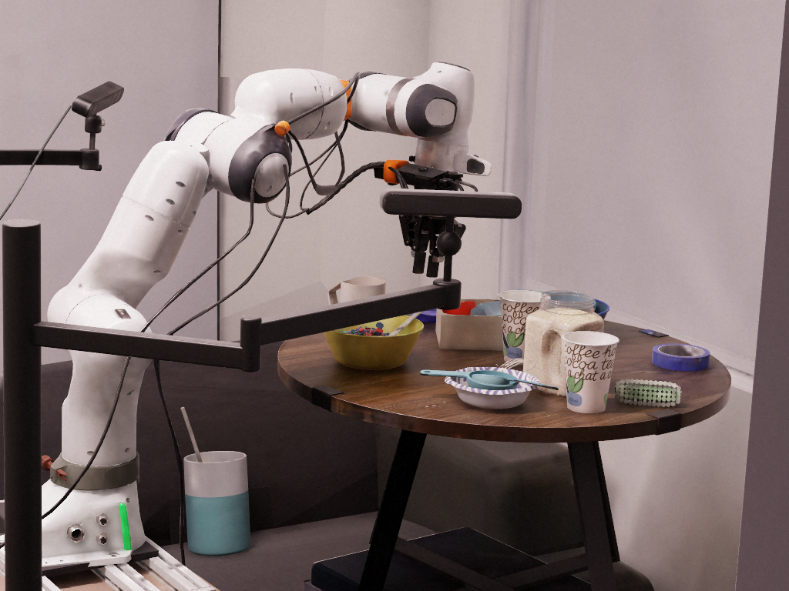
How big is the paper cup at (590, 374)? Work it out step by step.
Actual span ≈ 13.4 cm
Edges: (590, 331), (590, 413)
Span in pixels = 413 − 331 = 82 px
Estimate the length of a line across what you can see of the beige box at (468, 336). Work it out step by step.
Actual span ≈ 6.1 cm
Edges: (468, 349), (469, 315)
Span in pixels = √((469 − 468)² + (349 − 315)²) = 34 px
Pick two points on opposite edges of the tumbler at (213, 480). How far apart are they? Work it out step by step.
Actual span ≈ 13.8 cm
Edges: (185, 482), (247, 479)
Span in pixels = √((247 − 185)² + (482 − 479)²) = 62 px
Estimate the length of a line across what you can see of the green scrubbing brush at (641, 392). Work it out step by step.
Actual span ≈ 10.4 cm
Edges: (614, 390), (680, 395)
Span in pixels = √((680 − 614)² + (395 − 390)²) = 66 px
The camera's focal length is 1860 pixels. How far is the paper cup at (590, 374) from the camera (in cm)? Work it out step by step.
Distance = focal length × actual span / span in pixels = 1860 × 13.4 / 82 = 304.0 cm
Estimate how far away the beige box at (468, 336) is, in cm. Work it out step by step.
Distance = focal length × actual span / span in pixels = 1860 × 6.1 / 34 = 333.7 cm
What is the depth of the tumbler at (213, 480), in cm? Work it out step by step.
Distance = focal length × actual span / span in pixels = 1860 × 13.8 / 62 = 414.0 cm
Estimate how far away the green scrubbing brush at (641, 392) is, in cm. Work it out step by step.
Distance = focal length × actual span / span in pixels = 1860 × 10.4 / 66 = 293.1 cm
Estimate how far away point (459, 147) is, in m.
3.10
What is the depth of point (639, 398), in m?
2.94
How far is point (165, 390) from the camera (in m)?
4.18
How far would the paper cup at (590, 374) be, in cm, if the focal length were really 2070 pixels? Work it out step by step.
Distance = focal length × actual span / span in pixels = 2070 × 13.4 / 82 = 338.3 cm
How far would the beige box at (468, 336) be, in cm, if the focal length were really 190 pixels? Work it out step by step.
Distance = focal length × actual span / span in pixels = 190 × 6.1 / 34 = 34.1 cm
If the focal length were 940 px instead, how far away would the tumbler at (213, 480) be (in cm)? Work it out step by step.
Distance = focal length × actual span / span in pixels = 940 × 13.8 / 62 = 209.2 cm
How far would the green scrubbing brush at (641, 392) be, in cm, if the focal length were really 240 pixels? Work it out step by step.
Distance = focal length × actual span / span in pixels = 240 × 10.4 / 66 = 37.8 cm
